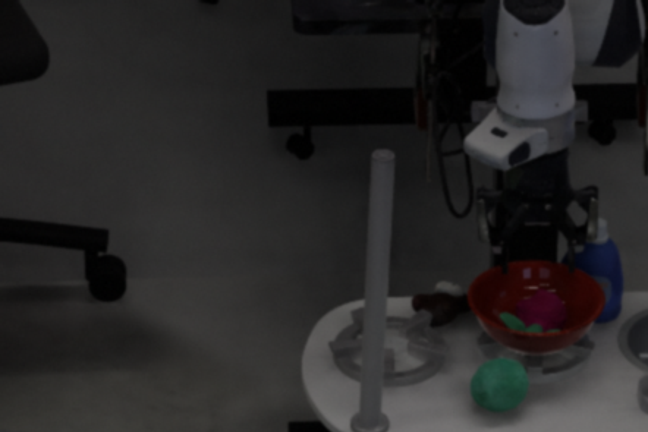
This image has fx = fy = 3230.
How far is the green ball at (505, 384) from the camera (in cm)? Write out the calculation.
Actual size ≈ 6.6 cm
Opposite edges: (470, 384), (529, 384)
Size in the image = 529 − 470 = 59 px
Depth = focal length × actual size / size in the image = 3230 × 6.6 / 59 = 361.3 cm
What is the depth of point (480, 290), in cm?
375.8
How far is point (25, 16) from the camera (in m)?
4.348
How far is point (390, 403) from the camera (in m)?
3.680
